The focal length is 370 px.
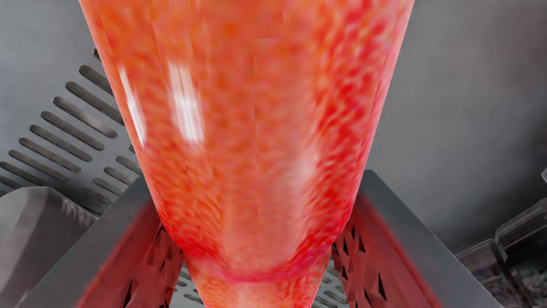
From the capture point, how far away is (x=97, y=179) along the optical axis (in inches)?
4.99

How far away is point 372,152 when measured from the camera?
0.401 feet

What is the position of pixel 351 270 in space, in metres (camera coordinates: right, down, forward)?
(0.012, 0.017, 0.056)

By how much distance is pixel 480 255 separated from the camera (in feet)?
0.432

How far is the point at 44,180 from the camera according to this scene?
0.124 meters

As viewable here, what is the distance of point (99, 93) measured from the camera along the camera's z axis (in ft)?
0.336

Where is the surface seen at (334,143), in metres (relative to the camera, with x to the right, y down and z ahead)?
(0.006, -0.001, 0.036)

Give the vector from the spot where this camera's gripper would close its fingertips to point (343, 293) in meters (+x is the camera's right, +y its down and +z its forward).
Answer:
(0.038, 0.058, 0.116)

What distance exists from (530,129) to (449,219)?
0.154 ft

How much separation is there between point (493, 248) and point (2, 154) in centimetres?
16.6

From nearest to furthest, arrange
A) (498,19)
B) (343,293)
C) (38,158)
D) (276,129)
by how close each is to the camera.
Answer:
(276,129) → (498,19) → (38,158) → (343,293)

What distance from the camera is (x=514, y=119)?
11.6 cm

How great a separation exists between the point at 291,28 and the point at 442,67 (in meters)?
0.091

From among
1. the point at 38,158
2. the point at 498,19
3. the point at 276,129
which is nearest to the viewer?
the point at 276,129

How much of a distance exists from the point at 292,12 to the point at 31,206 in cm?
11.0

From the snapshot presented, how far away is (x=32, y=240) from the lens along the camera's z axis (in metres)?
0.099

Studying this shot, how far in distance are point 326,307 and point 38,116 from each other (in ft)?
0.526

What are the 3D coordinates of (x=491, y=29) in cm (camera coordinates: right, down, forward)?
(5.6, -3.2, 9.5)

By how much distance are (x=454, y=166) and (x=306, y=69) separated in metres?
0.119

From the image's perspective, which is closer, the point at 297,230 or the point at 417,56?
the point at 297,230

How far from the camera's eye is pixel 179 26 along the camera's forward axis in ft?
0.080

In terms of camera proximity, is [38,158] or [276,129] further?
[38,158]

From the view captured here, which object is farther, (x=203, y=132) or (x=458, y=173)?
(x=458, y=173)

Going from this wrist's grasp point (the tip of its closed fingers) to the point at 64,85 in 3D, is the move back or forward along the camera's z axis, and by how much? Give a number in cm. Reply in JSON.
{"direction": "forward", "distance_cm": 2.9}

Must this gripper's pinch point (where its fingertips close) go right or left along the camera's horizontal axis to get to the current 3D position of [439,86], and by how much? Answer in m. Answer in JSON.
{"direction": "right", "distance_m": 0.050}

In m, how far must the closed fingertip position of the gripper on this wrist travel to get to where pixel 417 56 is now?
0.063

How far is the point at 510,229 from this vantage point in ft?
0.420
